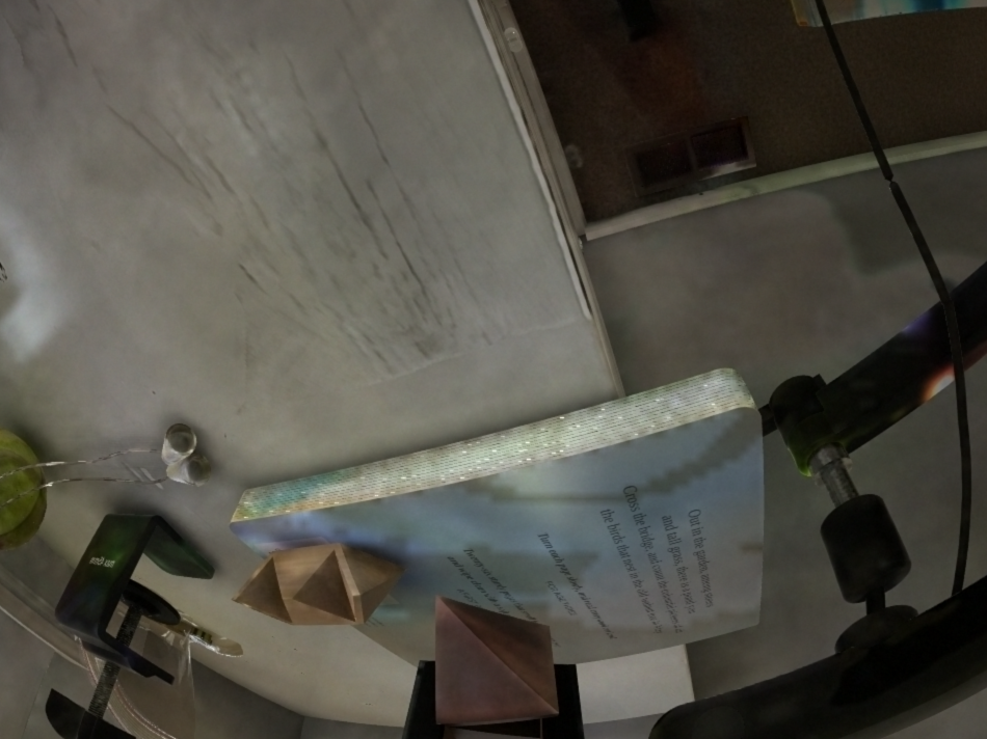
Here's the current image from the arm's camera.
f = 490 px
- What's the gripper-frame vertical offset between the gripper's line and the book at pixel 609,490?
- 2.5 cm up
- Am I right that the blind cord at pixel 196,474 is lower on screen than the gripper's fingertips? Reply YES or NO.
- NO
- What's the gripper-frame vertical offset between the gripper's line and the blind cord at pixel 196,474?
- 1.2 cm up
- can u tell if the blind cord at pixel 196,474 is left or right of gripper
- Left
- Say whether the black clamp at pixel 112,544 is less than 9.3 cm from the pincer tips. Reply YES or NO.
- NO
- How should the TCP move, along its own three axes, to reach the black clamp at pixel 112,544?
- 18.7 cm left; 3.6 cm down; 7.1 cm forward
